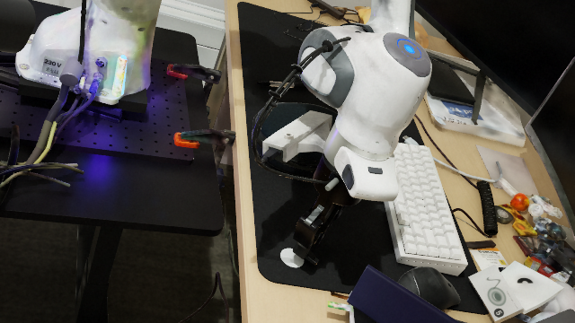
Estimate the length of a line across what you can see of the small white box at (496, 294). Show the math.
Physical size ≈ 8.8 cm
Edges: (481, 270), (510, 317)
Apparent size = √((510 − 481)² + (317 − 270)²) = 55 px
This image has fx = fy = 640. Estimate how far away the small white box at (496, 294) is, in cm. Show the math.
Distance = focal length × physical size ÷ apparent size = 640 × 8.8 ÷ 55 = 102.4 cm
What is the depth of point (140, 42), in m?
1.06
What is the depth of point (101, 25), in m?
1.02
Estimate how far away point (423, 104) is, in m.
1.52
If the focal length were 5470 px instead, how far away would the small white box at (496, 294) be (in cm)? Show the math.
Distance = focal length × physical size ÷ apparent size = 5470 × 8.8 ÷ 55 = 875.2 cm
